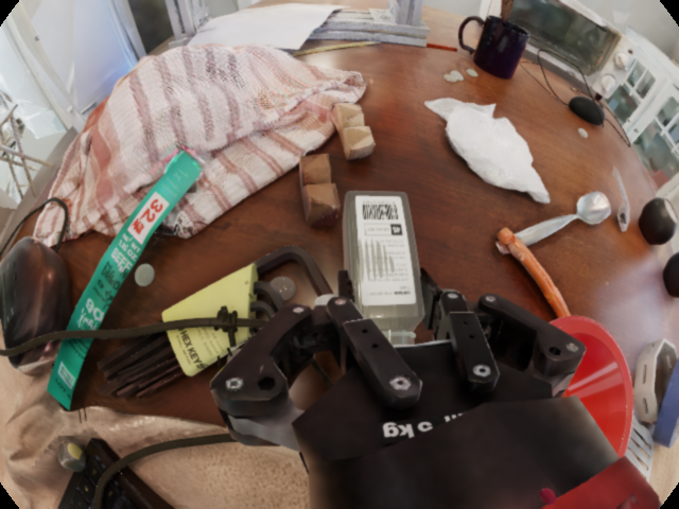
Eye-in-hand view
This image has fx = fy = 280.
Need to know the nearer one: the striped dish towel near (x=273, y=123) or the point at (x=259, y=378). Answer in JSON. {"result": "point at (x=259, y=378)"}
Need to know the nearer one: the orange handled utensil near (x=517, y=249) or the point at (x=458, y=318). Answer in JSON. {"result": "point at (x=458, y=318)"}
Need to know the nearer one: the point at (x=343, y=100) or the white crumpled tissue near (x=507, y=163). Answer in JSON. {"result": "white crumpled tissue near (x=507, y=163)"}
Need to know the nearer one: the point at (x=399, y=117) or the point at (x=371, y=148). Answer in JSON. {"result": "point at (x=371, y=148)"}
